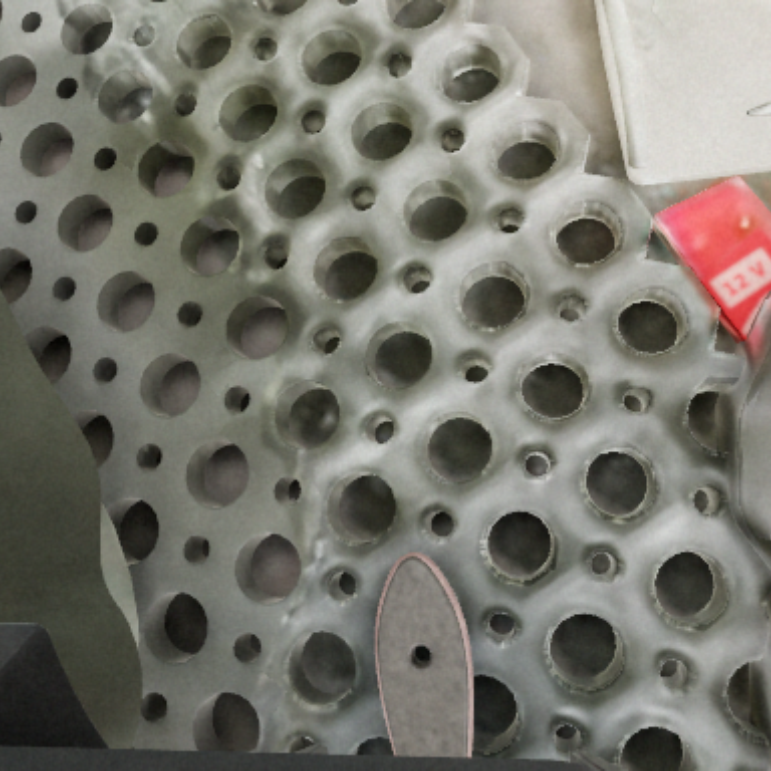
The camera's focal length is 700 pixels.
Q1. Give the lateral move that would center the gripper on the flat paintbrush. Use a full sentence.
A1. The sideways correction needed to align the end effector with the flat paintbrush is 5 mm to the left.

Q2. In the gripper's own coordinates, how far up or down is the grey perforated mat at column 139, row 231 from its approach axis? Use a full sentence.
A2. The up/down move of the end effector in its own frame that lines it up with the grey perforated mat at column 139, row 231 is 84 mm up.

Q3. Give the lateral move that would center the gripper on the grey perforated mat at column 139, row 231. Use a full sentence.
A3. The sideways correction needed to align the end effector with the grey perforated mat is 120 mm to the left.

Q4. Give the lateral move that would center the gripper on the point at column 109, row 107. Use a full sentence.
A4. The sideways correction needed to align the end effector with the point at column 109, row 107 is 141 mm to the left.

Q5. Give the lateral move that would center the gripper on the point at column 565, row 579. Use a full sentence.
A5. The sideways correction needed to align the end effector with the point at column 565, row 579 is 37 mm to the right.

